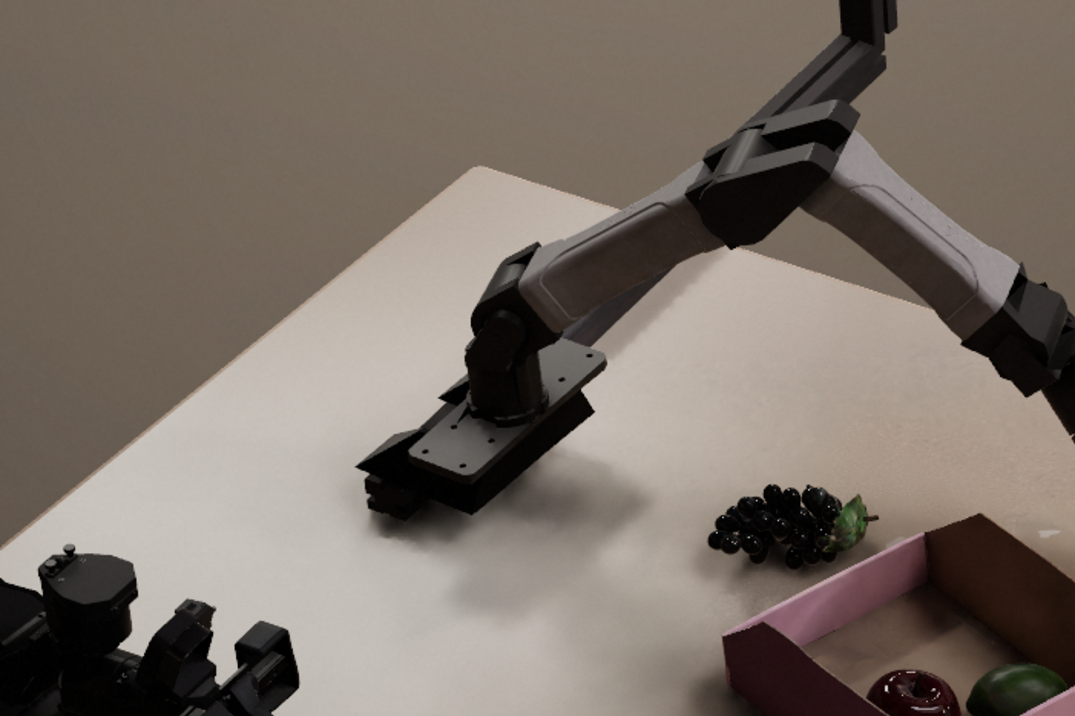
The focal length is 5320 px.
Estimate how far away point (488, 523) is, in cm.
454.4
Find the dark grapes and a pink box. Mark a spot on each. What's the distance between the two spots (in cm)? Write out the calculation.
Dark grapes: at (752, 531), depth: about 445.4 cm
Pink box: at (948, 630), depth: about 437.5 cm
Difference in the image plane: about 18.1 cm
Depth difference = 445.4 - 437.5 = 7.9 cm
Total distance = sqrt(difference in the image plane^2 + depth difference^2) = sqrt(18.1^2 + 7.9^2) = 19.7 cm
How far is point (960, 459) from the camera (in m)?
4.569
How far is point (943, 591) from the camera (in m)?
4.413
